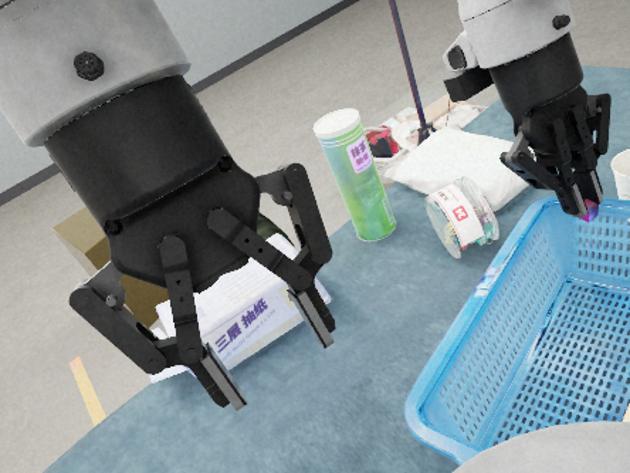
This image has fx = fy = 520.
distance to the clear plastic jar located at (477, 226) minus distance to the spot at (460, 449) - 254 millimeters.
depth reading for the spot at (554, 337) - 563 millimeters.
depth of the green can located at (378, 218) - 798 millimeters.
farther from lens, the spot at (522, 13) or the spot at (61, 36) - The spot at (522, 13).
